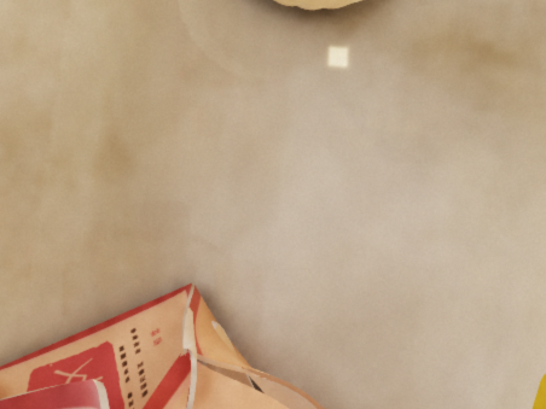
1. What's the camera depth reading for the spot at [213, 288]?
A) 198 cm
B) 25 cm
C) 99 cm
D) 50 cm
B
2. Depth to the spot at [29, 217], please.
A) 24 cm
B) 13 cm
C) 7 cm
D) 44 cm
A
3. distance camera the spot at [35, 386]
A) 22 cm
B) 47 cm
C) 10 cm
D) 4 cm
A
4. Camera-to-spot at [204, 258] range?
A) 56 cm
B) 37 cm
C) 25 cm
C
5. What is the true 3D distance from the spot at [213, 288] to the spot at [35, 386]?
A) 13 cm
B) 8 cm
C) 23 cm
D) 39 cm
B
